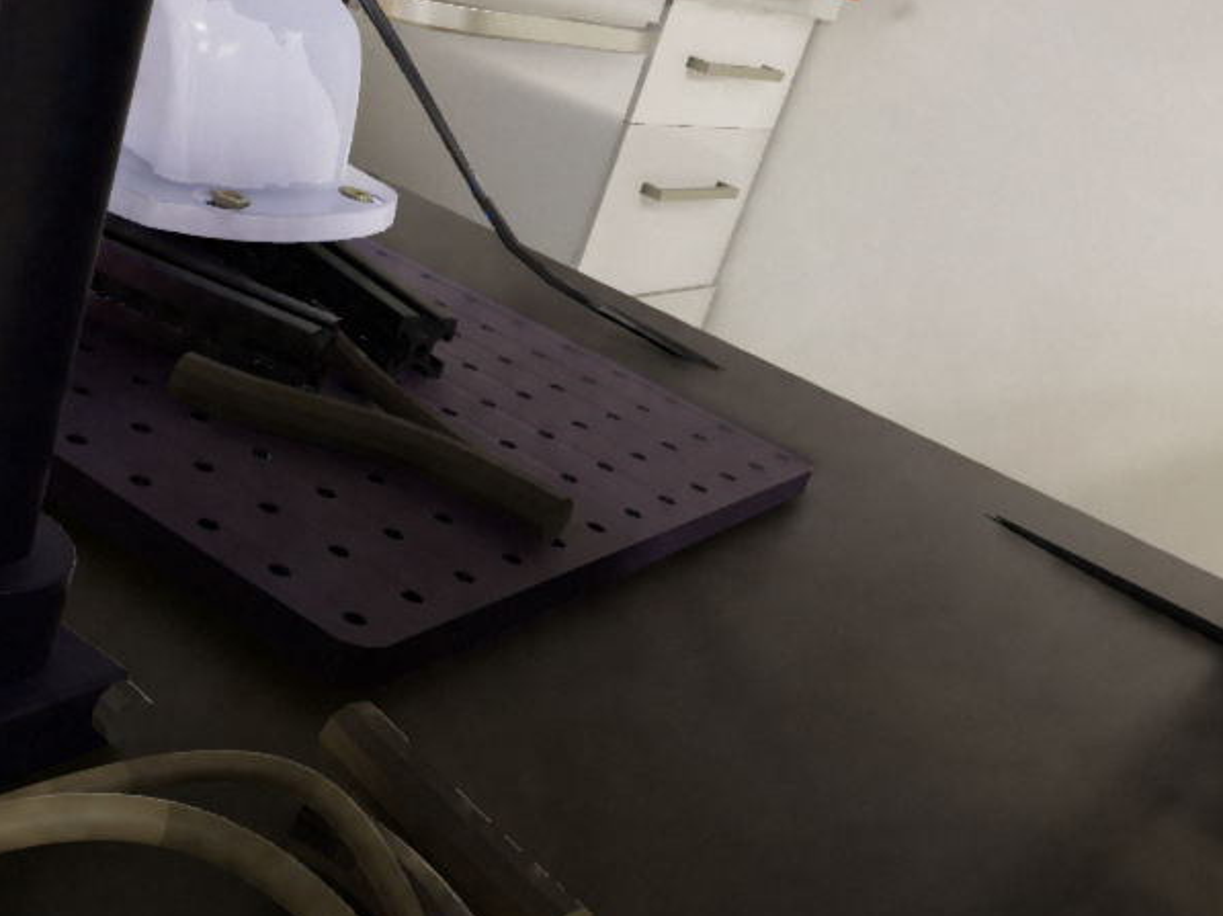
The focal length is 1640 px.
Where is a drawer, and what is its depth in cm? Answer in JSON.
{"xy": [646, 238], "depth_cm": 212.5}
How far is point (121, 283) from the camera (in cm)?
52.3
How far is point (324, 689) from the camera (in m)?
0.389
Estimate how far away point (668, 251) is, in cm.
220.1
